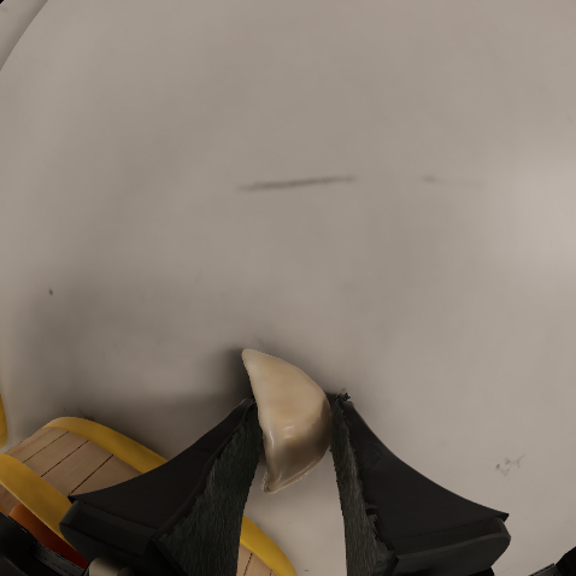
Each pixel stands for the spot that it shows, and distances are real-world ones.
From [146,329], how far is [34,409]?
0.15m

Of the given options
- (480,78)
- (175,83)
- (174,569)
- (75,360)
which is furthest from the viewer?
(75,360)

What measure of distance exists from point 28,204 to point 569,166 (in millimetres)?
273

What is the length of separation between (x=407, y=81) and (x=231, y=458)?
0.442 feet

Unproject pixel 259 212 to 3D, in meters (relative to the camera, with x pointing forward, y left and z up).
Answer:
(0.097, 0.010, 0.025)

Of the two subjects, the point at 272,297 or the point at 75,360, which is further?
the point at 75,360

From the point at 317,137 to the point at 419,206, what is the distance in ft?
0.14

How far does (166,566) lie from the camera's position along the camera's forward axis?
30 millimetres

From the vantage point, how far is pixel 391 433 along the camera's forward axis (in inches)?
3.81

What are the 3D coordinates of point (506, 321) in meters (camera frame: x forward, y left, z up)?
(0.084, -0.078, -0.012)

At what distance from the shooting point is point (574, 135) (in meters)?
0.07

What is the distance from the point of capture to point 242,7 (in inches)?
3.48

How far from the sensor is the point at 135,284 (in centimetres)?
11.0

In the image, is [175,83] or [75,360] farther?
[75,360]

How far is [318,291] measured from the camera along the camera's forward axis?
0.315ft

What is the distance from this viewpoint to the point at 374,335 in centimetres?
9.4

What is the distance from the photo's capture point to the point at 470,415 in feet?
0.30
